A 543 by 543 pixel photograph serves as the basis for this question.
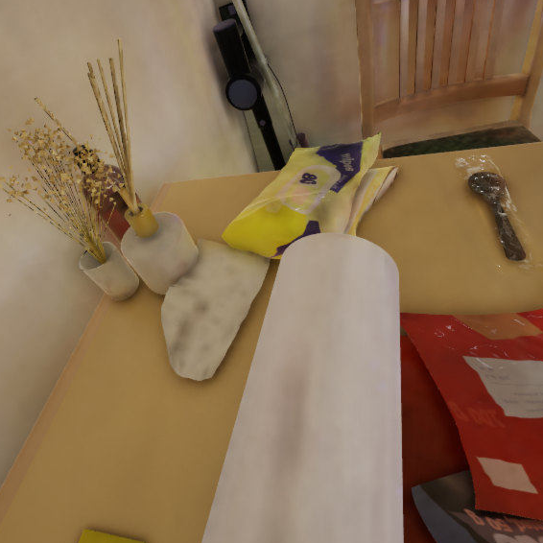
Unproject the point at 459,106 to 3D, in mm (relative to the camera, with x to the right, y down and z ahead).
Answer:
(604, -536, 1073)

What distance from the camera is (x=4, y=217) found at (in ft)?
1.07

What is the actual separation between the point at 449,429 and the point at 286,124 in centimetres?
97.1

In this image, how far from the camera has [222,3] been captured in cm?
92.3

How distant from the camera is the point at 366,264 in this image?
0.27 meters

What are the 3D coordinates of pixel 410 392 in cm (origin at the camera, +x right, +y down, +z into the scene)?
(10.8, 9.3, 28.6)

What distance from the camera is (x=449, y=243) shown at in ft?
1.25

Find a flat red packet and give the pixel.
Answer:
[535,401]

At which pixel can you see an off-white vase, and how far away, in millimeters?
(147, 252), 364 millimeters

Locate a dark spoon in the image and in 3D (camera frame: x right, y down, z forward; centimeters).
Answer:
(488,180), at (25.9, -11.1, 40.9)

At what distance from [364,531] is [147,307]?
31.9 cm

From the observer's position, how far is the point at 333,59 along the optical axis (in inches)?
39.99

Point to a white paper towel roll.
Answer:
(324, 360)

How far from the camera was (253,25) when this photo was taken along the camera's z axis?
96.2cm

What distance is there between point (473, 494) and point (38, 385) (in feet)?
1.32

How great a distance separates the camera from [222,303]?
36.5cm

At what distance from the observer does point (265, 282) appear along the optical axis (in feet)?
1.32

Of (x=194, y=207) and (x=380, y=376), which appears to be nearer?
(x=380, y=376)

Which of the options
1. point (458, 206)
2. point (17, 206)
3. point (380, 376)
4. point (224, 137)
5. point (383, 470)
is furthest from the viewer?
point (224, 137)

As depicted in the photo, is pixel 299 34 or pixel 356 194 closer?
pixel 356 194

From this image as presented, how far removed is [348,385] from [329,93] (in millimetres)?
1118
